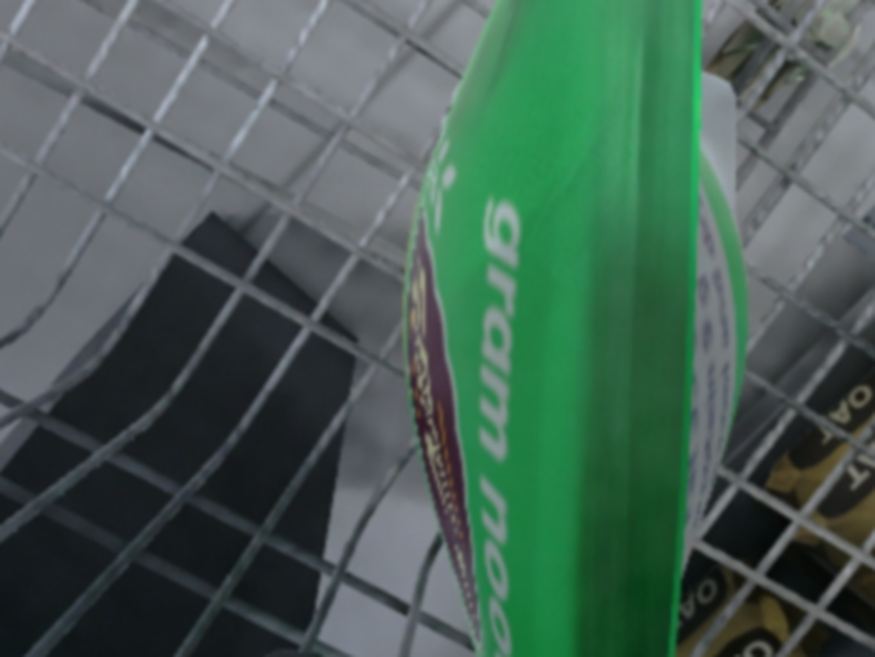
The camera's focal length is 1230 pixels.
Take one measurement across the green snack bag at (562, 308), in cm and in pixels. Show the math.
Physical size: about 6.8 cm
Opposite edges: (403, 308), (747, 308)
Size in the image = 747 - 403 = 344 px
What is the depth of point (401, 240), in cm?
88.7
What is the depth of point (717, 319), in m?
0.23
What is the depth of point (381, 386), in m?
0.92
